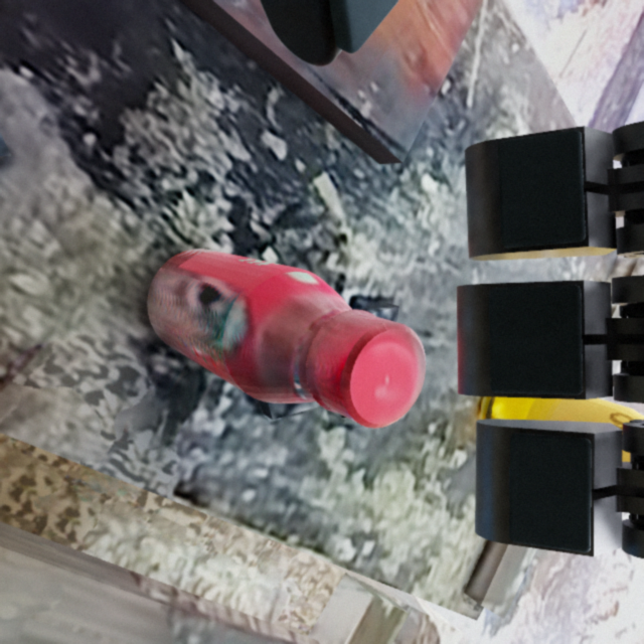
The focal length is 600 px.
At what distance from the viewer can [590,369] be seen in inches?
4.79

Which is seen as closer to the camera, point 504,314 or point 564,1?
point 504,314

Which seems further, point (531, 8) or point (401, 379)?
point (531, 8)

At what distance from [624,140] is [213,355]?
17.0 cm

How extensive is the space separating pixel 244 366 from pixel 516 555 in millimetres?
401

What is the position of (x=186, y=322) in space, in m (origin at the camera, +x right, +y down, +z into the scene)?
(-0.060, 0.000, 0.264)

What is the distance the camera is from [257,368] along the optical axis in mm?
224

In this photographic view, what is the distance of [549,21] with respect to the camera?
152.7cm

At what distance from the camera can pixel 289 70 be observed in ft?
1.042

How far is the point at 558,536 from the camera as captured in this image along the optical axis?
0.118m

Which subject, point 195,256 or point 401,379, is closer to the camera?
point 401,379

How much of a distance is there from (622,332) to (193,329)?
0.584 feet

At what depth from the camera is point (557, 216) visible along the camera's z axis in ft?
0.391

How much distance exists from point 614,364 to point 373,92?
36.3 centimetres

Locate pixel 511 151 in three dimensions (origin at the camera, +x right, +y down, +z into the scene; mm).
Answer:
(39, -35, 122)

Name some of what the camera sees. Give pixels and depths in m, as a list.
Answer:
- red capped bottle (269, 334): 0.218 m

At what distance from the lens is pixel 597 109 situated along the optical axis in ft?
5.587

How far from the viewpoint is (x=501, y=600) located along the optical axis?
0.521m
